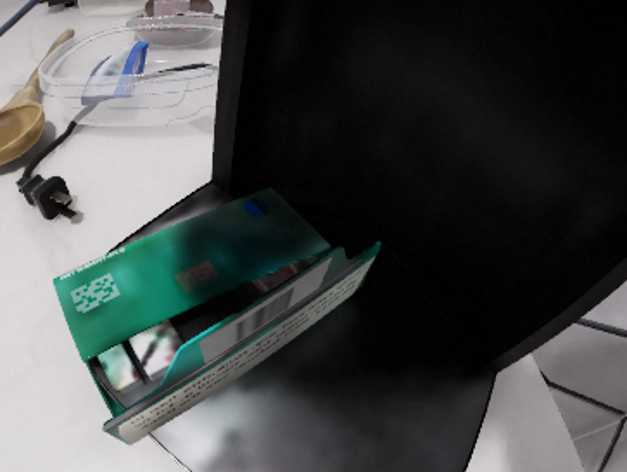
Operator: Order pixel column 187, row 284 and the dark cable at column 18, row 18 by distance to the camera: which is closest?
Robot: Pixel column 187, row 284.
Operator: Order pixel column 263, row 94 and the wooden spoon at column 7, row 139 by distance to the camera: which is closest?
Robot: Pixel column 263, row 94.
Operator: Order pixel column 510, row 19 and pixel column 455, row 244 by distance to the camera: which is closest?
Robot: Pixel column 510, row 19.
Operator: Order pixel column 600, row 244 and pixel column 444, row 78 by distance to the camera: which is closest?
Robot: Pixel column 600, row 244.
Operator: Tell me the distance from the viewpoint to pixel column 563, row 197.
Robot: 90 mm.
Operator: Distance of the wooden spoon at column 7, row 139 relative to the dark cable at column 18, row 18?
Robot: 136 mm.
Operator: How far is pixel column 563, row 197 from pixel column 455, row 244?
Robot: 50 mm.
